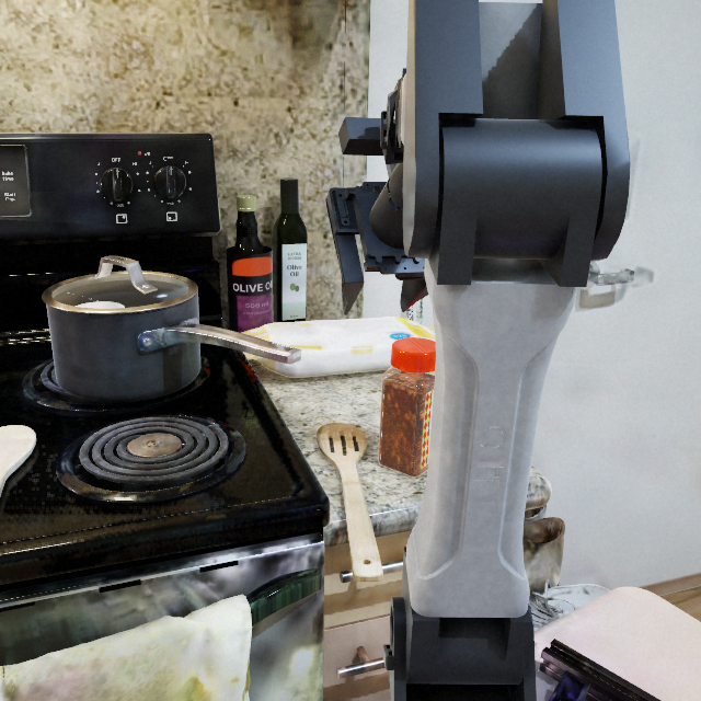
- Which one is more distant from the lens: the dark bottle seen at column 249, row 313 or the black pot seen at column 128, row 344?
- The dark bottle.
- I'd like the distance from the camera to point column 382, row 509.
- 30.1 inches.
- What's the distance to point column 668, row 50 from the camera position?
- 54.5 inches.
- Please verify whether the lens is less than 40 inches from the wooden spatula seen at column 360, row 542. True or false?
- True.
